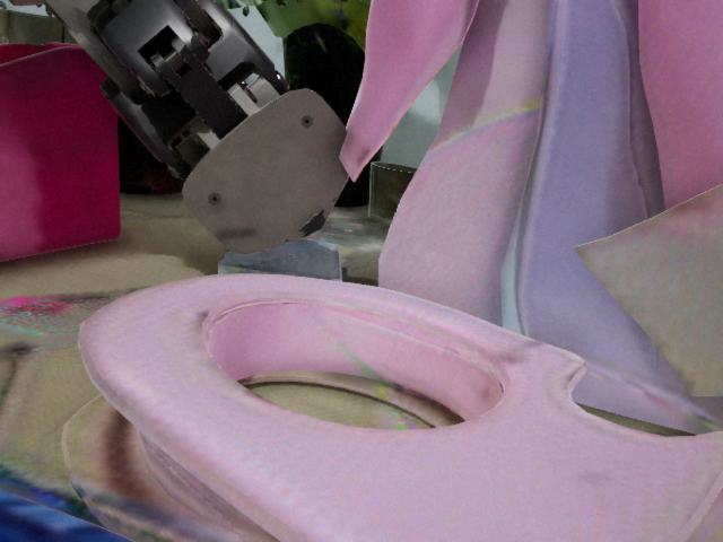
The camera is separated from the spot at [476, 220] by 0.200 m.
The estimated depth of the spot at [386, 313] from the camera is 0.167 m.
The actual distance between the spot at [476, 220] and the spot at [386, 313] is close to 0.053 m.
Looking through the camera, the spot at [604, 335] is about 0.169 m away.
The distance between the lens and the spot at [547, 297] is 0.175 m.
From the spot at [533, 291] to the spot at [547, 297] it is 0.004 m.
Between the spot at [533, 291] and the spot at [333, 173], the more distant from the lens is the spot at [333, 173].
